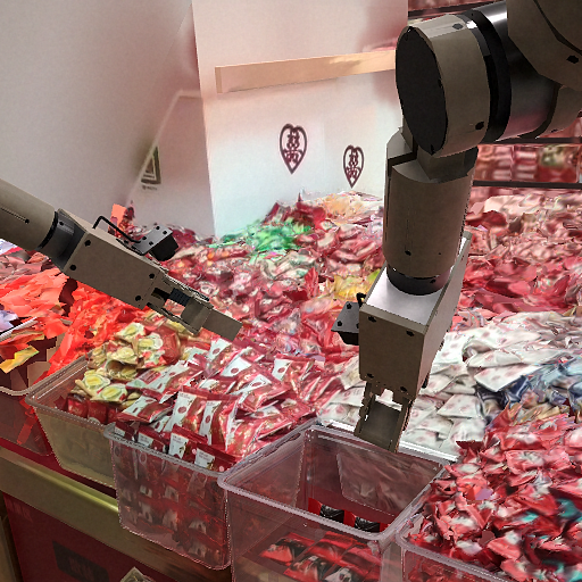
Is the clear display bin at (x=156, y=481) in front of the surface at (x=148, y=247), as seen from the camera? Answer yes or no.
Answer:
No.
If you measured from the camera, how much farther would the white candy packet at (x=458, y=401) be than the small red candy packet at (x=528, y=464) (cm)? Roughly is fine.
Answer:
20
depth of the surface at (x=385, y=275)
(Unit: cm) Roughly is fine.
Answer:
40
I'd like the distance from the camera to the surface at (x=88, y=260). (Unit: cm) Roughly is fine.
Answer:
55
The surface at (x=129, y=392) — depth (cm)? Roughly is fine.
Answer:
91
